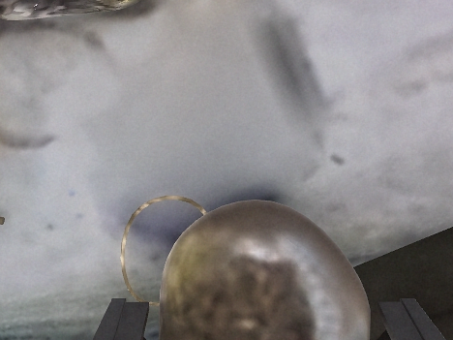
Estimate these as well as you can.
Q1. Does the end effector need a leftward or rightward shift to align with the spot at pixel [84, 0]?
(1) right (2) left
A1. 2

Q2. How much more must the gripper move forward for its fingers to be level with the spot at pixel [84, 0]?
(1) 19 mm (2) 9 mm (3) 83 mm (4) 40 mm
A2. 1

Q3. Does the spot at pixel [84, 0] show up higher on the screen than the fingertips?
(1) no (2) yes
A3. 2

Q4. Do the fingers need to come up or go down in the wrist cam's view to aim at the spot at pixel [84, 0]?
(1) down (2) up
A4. 2

